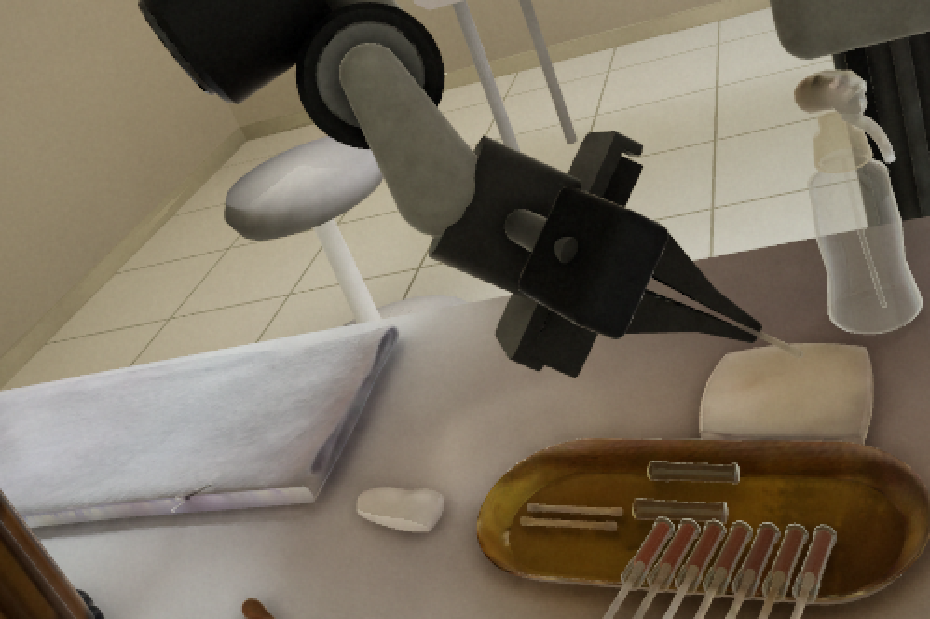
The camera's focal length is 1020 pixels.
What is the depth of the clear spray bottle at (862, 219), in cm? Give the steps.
Physical size ≈ 4.3 cm
Edges: (814, 228), (899, 213)
Apparent size = √((899 - 814)² + (228 - 213)²) = 86 px
Distance = focal length · physical size / apparent size = 1020 · 4.3 / 86 = 51.0 cm
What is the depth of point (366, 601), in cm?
48.9
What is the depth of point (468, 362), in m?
0.65
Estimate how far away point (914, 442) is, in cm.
46.7
